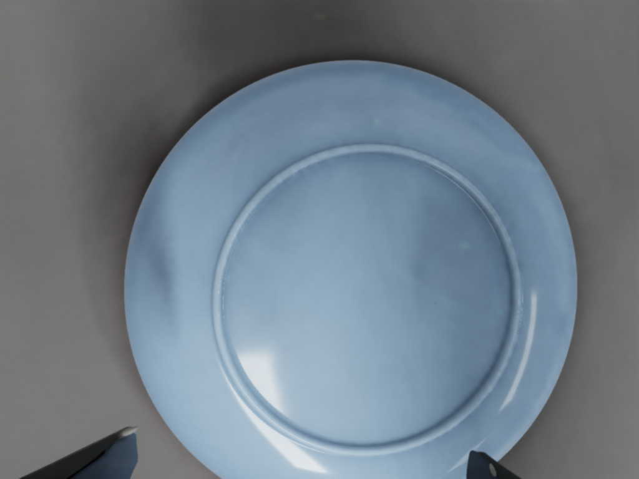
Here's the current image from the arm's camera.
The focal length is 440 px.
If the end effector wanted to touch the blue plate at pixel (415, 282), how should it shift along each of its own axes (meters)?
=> The move is 0.04 m right, 0.03 m up and 0.06 m forward.
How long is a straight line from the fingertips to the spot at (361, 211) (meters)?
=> 0.09 m, roughly.
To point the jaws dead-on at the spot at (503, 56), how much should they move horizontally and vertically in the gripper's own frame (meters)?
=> Move 0.09 m right and 0.13 m up.
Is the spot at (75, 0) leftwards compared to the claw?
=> yes
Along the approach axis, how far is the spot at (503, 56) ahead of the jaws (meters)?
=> 0.10 m from the fingertips.
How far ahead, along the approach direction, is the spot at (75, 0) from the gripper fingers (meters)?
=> Estimated 0.09 m.
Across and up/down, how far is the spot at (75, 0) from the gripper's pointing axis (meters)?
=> In the gripper's frame, pointing the fingers straight at the spot at (75, 0) calls for a shift of 0.10 m left and 0.15 m up.
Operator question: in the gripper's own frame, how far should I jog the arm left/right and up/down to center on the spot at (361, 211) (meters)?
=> To line the gripper up with the spot at (361, 211) in its own frame, it should move 0.02 m right and 0.06 m up.
